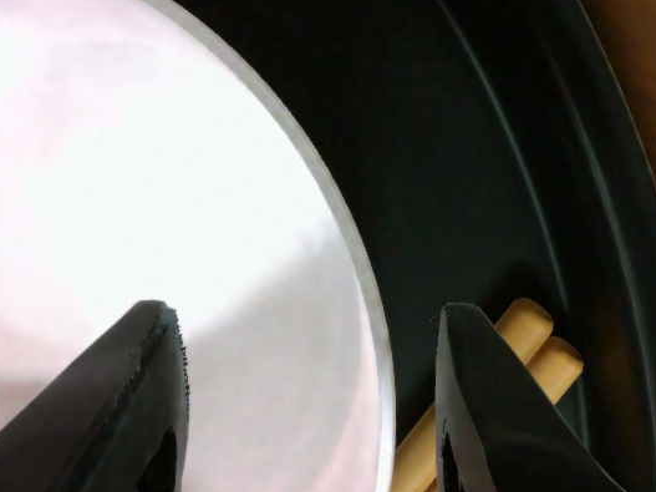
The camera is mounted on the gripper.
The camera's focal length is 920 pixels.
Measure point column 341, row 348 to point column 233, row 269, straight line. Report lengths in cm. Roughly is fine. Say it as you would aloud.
Two centimetres.
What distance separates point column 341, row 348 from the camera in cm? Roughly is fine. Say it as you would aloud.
Sixteen centimetres.
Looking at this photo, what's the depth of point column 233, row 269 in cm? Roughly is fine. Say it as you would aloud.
Sixteen centimetres.
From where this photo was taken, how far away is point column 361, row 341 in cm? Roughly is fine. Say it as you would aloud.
Fifteen centimetres.
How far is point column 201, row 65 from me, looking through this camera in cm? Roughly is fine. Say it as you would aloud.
Fourteen centimetres.
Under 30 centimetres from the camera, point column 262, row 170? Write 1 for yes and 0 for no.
1
